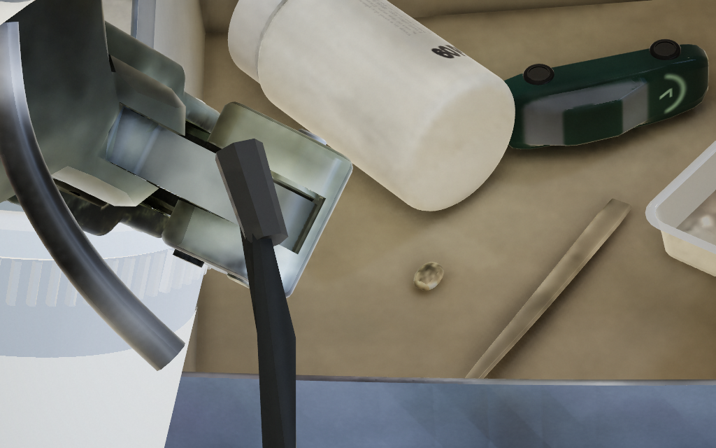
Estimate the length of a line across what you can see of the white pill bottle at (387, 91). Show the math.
Physical size ≈ 8.9 cm
Edge pixels: (277, 10), (493, 170)
Size in the image = sqrt((493 - 277)^2 + (170 - 10)^2) = 269 px
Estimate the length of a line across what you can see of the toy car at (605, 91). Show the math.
Physical size ≈ 2.6 cm
Edge pixels: (599, 58), (615, 136)
Size in the image = sqrt((615 - 599)^2 + (136 - 58)^2) = 80 px
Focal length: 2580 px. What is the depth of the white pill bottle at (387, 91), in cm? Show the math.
Distance from the camera = focal length * physical size / size in the image = 2580 * 8.9 / 269 = 85.4 cm
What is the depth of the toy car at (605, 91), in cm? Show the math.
Distance from the camera = focal length * physical size / size in the image = 2580 * 2.6 / 80 = 83.8 cm
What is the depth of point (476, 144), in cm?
83.8
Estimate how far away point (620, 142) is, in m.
0.866
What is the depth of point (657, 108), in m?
0.864
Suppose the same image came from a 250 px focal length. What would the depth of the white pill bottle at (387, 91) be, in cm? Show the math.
Distance from the camera = focal length * physical size / size in the image = 250 * 8.9 / 269 = 8.3 cm
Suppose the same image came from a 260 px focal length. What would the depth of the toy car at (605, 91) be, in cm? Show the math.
Distance from the camera = focal length * physical size / size in the image = 260 * 2.6 / 80 = 8.4 cm
